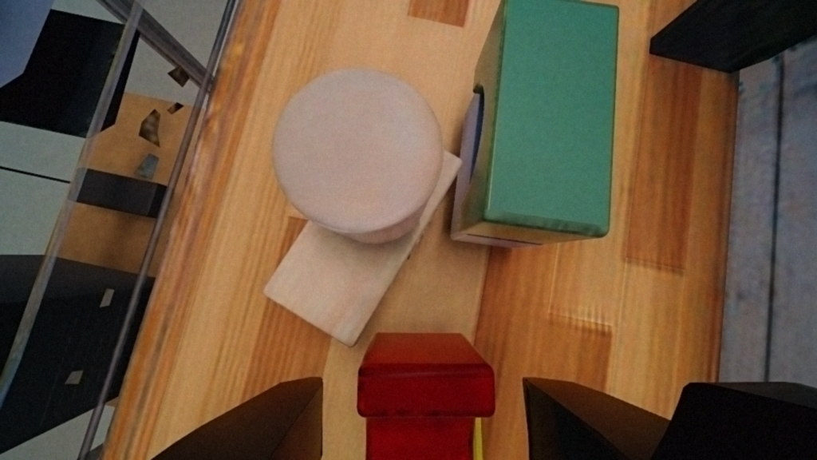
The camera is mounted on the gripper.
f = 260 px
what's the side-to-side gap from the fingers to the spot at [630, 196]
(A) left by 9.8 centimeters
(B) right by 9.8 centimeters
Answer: (B)
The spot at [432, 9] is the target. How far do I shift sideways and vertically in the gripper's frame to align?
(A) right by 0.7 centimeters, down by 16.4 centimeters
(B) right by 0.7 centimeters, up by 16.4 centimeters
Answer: (B)
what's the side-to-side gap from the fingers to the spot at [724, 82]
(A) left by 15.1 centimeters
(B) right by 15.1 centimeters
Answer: (B)
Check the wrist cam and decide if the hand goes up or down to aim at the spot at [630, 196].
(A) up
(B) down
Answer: (A)
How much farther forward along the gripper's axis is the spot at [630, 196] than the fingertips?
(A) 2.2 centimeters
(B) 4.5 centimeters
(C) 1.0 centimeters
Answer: (B)
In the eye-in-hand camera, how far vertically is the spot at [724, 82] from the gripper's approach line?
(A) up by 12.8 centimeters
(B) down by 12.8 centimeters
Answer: (A)
